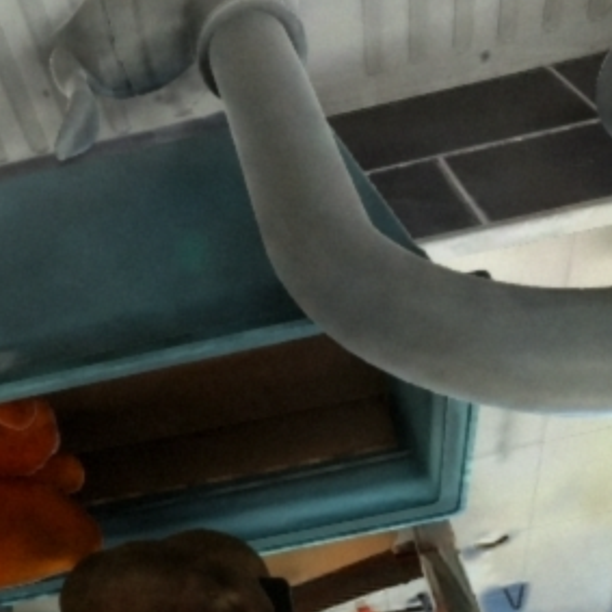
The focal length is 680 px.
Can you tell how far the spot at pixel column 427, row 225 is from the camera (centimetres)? 24.2cm.
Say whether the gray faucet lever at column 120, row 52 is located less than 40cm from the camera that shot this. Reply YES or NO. YES.
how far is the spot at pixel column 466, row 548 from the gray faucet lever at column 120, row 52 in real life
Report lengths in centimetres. 189.3cm.
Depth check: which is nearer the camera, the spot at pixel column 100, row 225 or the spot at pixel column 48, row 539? The spot at pixel column 48, row 539.
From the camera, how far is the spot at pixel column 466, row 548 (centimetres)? 188.2cm.
